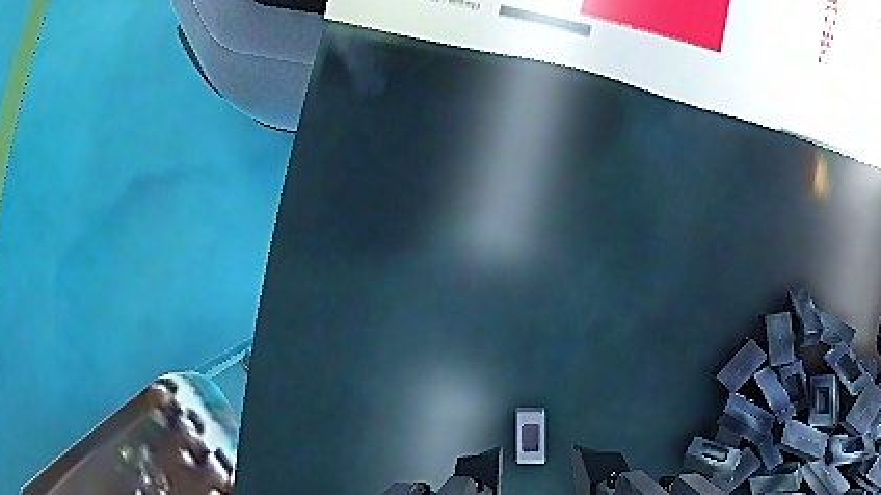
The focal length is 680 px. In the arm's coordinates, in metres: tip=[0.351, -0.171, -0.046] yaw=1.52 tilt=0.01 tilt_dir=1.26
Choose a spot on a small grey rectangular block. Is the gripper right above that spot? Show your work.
Small grey rectangular block: at (528, 437)
Going straight down, the gripper lands at: (534, 437)
Gap right in the picture ~ -0.002 m
Gap up in the picture ~ 0.000 m
Picture right, in the arm's axes = (cos(yaw), sin(yaw)) = (cos(1.52), sin(1.52)) = (0.051, 0.999)
Picture up, in the arm's axes = (-sin(yaw), cos(yaw)) = (-0.999, 0.051)
Move = gap right * picture right + gap up * picture up = -0.002 * (0.051, 0.999) + 0.000 * (-0.999, 0.051) = (0.000, -0.002) m
New position = tip + move = (0.351, -0.171) + (0.000, -0.002) = (0.351, -0.173) m
Length of the move = sqrt(0.000**2 + (-0.002)**2) = 0.002 m
Lined up (within 0.02 m)? 0.002 < 0.02, so yes
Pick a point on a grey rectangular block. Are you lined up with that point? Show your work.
Grey rectangular block: at (751, 358)
Going straight down, the gripper lands at: (534, 437)
Gap right in the picture ~ 0.082 m
Gap up in the picture ~ 0.027 m
Picture right, in the arm's axes = (cos(yaw), sin(yaw)) = (cos(1.52), sin(1.52)) = (0.051, 0.999)
Picture up, in the arm's axes = (-sin(yaw), cos(yaw)) = (-0.999, 0.051)
Move = gap right * picture right + gap up * picture up = 0.082 * (0.051, 0.999) + 0.027 * (-0.999, 0.051) = (-0.023, 0.083) m
New position = tip + move = (0.351, -0.171) + (-0.023, 0.083) = (0.328, -0.088) m
Length of the move = sqrt((-0.023)**2 + 0.083**2) = 0.086 m
Lined up (within 0.02 m)? 0.086 >= 0.02, so no
